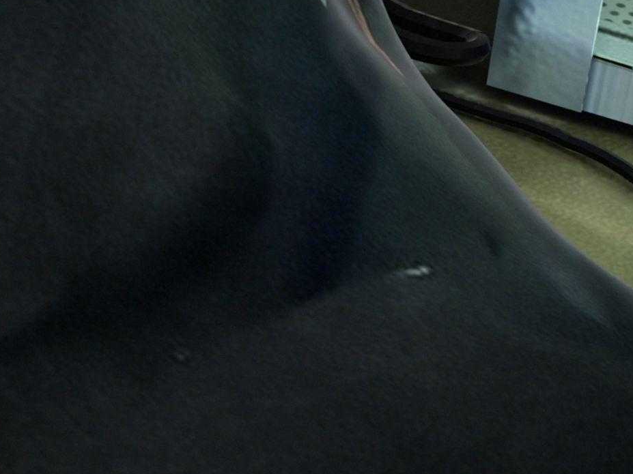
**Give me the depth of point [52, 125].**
678 mm

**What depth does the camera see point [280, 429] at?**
659 mm

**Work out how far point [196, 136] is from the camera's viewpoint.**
698 mm

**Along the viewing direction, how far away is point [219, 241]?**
689 mm

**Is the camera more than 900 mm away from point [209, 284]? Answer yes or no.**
no

